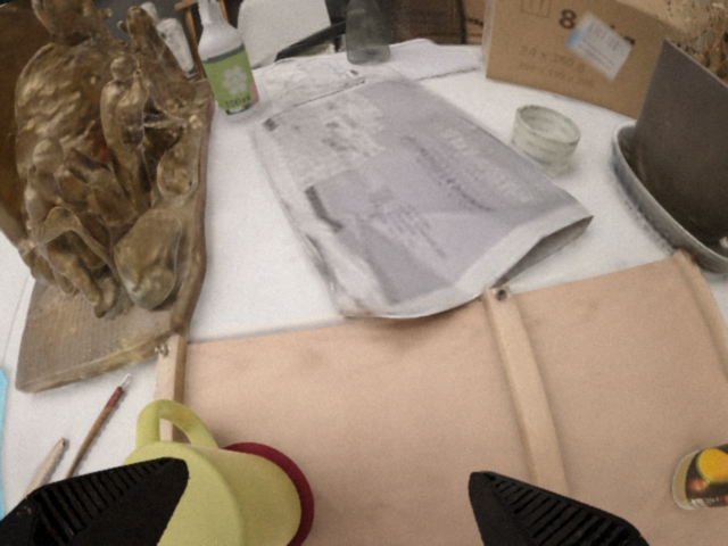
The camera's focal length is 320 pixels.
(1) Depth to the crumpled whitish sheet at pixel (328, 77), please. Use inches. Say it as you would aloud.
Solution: Nineteen inches.
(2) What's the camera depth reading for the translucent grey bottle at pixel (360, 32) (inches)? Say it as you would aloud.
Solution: Eighteen inches.
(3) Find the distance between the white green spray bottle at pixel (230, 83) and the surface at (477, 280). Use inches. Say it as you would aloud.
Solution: Sixteen inches.
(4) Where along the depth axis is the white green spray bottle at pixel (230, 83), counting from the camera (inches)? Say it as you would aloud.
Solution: Fifteen inches.
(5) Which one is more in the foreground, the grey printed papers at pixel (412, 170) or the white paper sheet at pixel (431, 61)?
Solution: The grey printed papers.
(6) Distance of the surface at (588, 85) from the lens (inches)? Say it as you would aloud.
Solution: Sixteen inches.
